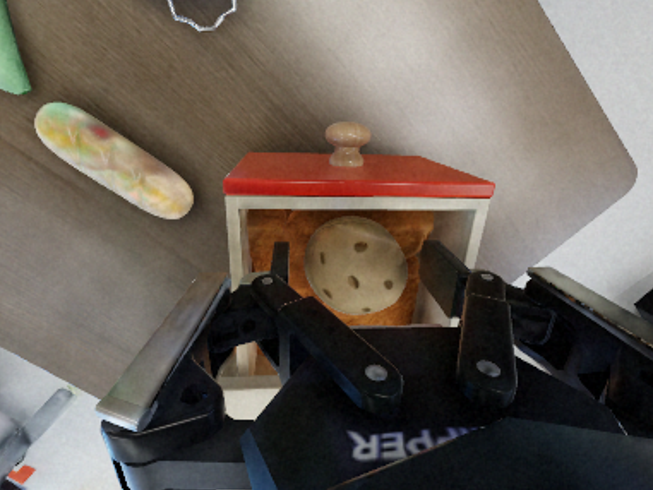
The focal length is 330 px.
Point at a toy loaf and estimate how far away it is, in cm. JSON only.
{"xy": [84, 134], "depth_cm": 19.2}
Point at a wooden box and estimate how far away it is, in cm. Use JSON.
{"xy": [345, 167], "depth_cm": 16.6}
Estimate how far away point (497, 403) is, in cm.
7.0
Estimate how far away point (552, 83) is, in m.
0.22
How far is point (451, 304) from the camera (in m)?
0.14
